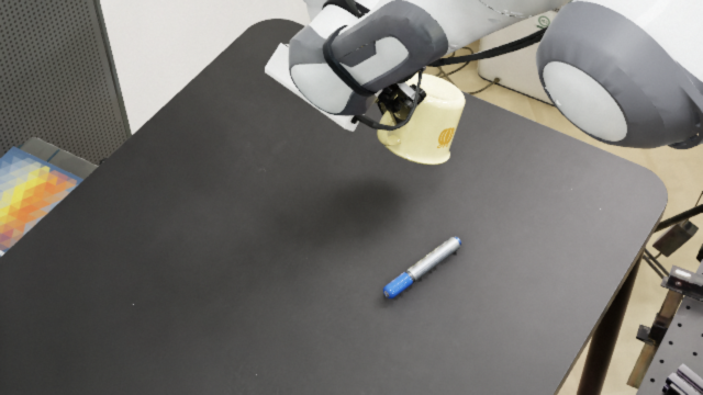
I'd like the distance from the camera to the surface at (260,67). Report lengths in m. No need to be exact. Tell me briefly.
Answer:
Close to 1.6 m.
What's the distance to the surface at (403,330) from the camera position? Report lengths in m. No need to be exact. Tell me briefly.
Answer:
Somewhere near 1.3 m.
Depth of the surface at (684,312) from the viewer? Report lengths in m. No need to be exact. Tell me briefly.
Answer:
1.3 m from the camera.
